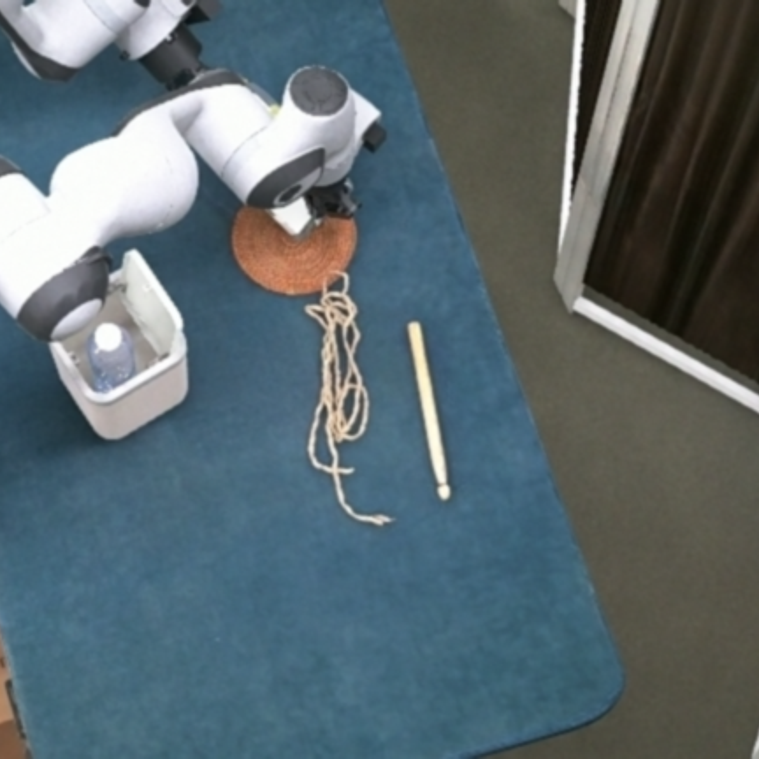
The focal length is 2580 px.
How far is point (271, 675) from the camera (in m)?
3.125
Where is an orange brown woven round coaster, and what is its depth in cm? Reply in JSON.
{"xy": [304, 260], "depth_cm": 330.8}
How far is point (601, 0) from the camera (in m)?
3.738
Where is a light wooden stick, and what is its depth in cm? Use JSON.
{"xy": [420, 359], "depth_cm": 325.1}
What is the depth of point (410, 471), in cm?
321.7
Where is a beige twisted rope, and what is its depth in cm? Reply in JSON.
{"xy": [331, 424], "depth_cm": 323.2}
